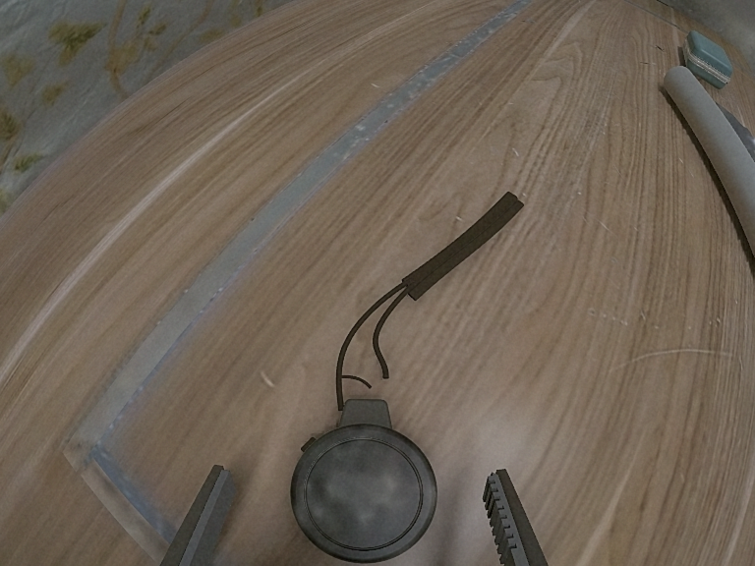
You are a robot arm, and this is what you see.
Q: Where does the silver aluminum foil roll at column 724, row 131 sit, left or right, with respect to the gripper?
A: right
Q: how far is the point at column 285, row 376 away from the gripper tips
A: about 7 cm
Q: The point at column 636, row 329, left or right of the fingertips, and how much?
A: 16 cm right
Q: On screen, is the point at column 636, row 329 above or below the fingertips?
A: above
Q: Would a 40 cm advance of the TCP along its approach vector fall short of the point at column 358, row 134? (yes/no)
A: no
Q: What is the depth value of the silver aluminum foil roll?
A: about 24 cm
